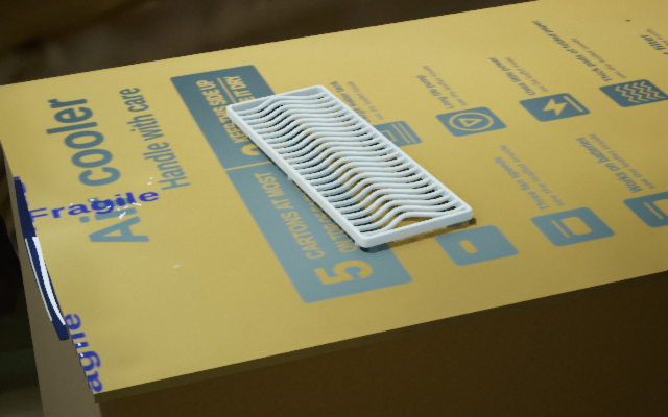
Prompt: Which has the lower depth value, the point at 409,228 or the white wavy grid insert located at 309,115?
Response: the point at 409,228

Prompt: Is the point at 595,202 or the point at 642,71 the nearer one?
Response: the point at 595,202

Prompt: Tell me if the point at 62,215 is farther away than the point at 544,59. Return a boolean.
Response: false

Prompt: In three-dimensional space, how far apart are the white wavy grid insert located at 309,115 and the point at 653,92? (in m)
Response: approx. 0.284 m

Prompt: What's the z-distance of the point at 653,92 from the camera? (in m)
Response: approx. 1.211 m

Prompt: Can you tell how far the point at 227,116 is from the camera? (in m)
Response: approx. 1.196 m

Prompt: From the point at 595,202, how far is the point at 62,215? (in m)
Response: approx. 0.379 m

